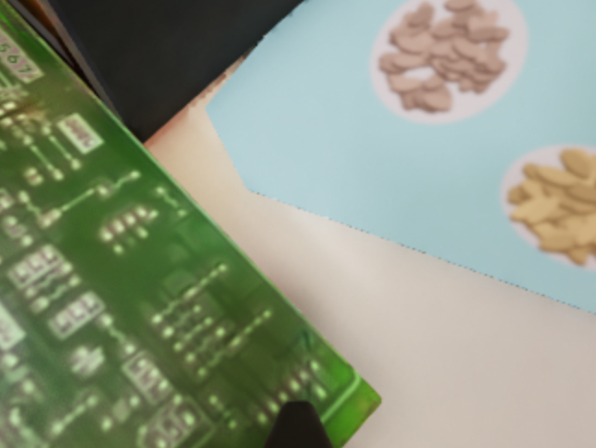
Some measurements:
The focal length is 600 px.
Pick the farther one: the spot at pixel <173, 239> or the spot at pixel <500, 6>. The spot at pixel <500, 6>.
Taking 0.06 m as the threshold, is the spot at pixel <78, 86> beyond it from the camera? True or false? True.
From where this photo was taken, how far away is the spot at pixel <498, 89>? About 0.154 m.
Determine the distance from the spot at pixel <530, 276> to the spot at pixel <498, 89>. About 0.049 m.
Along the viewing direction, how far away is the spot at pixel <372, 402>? About 0.119 m.
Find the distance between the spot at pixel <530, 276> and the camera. About 0.141 m.
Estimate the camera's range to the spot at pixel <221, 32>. About 0.139 m.
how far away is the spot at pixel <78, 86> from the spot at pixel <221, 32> About 0.036 m.
